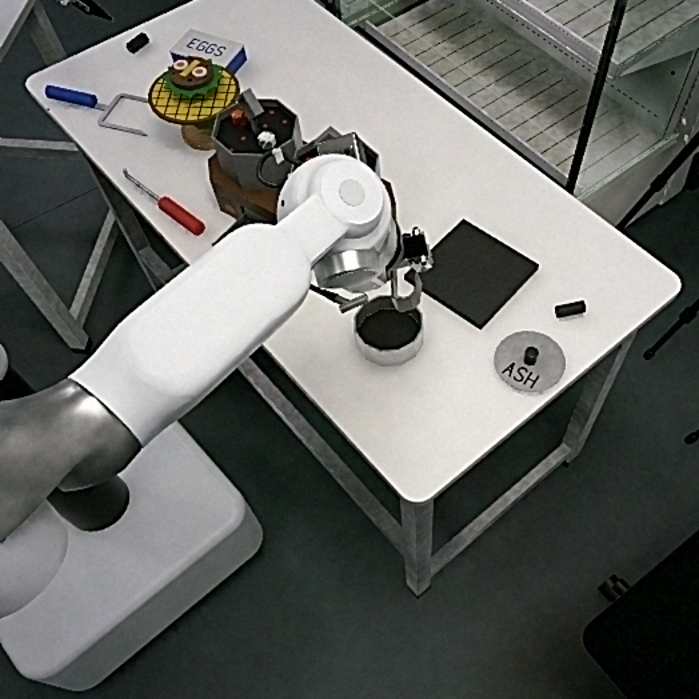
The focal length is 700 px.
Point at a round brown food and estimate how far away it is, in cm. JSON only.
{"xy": [187, 75], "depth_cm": 120.4}
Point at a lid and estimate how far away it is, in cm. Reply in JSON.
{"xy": [546, 368], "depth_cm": 106.9}
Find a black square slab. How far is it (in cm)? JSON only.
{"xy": [483, 276], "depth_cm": 114.3}
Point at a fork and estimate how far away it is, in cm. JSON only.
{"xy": [58, 91], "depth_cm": 133.9}
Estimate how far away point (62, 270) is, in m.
2.077
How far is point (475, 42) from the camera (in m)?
2.125
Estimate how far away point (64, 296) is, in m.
2.031
